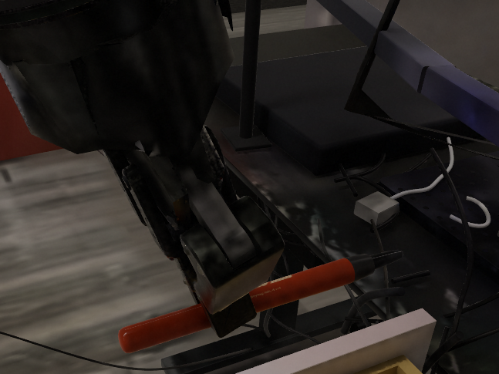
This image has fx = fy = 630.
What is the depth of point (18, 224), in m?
2.165
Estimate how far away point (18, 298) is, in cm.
184.0
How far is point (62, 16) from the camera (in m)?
0.165
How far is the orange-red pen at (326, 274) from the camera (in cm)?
31.5
